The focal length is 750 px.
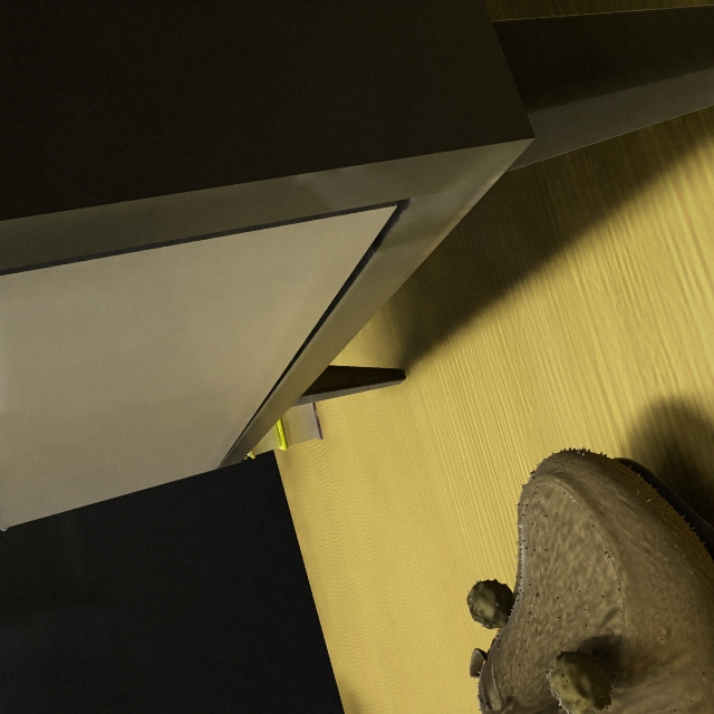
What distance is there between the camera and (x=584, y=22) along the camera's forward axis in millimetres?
165

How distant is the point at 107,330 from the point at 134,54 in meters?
0.060

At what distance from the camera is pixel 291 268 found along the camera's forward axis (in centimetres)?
14.5

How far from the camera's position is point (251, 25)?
0.111 metres

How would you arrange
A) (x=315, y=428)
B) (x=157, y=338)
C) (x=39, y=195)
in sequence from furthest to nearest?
(x=315, y=428) → (x=157, y=338) → (x=39, y=195)

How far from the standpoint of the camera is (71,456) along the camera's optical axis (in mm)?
271

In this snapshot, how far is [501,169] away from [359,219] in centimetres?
2.6

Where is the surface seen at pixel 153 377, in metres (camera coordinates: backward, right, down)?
(-0.195, -0.053, 0.005)

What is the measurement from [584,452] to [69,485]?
22.7 cm

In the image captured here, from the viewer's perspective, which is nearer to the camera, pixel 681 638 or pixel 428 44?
pixel 428 44

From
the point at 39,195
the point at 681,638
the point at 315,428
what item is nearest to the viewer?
the point at 39,195

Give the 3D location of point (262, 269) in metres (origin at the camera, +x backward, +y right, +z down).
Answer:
(-0.140, -0.018, -0.016)

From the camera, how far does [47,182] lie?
9.6 centimetres

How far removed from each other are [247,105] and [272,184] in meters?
0.012

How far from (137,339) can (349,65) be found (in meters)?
0.076

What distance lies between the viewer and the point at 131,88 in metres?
0.103

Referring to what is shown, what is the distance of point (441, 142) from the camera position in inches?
4.50

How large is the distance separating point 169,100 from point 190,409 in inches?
6.34

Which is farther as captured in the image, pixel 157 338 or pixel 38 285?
pixel 157 338

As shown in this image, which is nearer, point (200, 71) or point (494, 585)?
point (200, 71)

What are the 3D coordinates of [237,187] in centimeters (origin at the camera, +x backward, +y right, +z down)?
(-10.5, -1.7, -2.4)

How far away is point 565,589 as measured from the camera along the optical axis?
0.249 meters

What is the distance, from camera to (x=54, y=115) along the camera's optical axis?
3.90 inches
